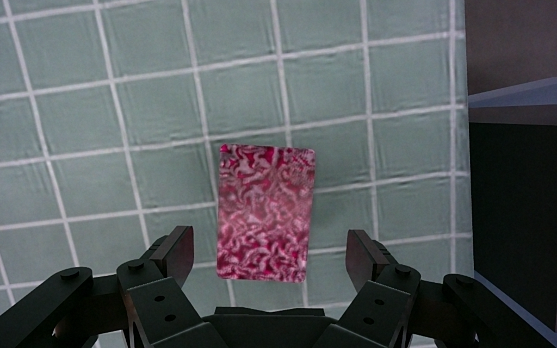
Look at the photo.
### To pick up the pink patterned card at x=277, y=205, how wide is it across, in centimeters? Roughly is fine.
6 centimeters.

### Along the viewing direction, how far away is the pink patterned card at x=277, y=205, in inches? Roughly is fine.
7 inches.

